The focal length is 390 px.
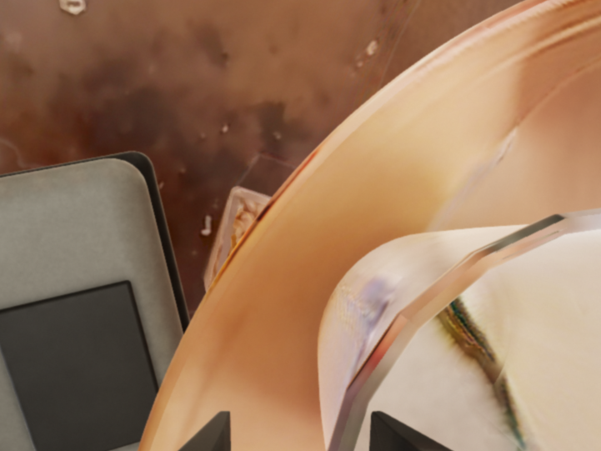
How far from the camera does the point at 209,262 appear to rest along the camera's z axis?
2.049ft

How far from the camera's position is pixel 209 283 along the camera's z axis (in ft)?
1.81

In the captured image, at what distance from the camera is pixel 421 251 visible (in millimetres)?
121

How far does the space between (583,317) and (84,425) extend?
0.49 m

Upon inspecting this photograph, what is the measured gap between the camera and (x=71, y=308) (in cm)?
40.4

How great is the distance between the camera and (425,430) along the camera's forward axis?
0.589 feet

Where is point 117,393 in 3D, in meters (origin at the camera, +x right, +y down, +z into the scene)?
(-0.215, 0.196, 0.433)

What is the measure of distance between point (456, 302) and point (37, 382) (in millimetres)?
448

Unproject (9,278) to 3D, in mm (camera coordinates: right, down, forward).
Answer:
(-312, 56, 387)

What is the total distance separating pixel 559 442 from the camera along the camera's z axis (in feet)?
0.52

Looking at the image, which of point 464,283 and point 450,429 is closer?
point 464,283

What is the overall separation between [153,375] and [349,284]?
0.39 m

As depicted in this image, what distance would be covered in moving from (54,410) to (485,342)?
17.98 inches

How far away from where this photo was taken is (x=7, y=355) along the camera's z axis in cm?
39.2

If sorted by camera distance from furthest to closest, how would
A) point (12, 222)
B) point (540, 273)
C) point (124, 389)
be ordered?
point (124, 389), point (12, 222), point (540, 273)

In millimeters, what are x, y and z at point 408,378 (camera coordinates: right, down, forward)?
(47, 68, 179)

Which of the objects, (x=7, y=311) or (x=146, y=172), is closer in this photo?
(x=7, y=311)

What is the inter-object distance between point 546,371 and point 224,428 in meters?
0.14

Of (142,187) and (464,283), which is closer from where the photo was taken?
(464,283)

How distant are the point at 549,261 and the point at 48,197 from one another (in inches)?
16.99

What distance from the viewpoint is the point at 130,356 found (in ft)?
1.41

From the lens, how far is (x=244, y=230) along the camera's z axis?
0.65 metres

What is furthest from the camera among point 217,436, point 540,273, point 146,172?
point 146,172
